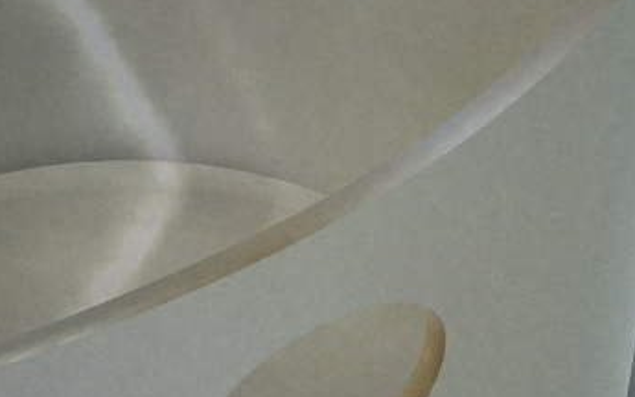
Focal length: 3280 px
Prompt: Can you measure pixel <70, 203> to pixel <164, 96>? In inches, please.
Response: 0.8 inches

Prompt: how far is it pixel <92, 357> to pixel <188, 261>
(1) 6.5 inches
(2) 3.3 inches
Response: 1

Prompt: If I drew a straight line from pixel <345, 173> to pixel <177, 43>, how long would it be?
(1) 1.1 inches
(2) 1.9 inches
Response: 1

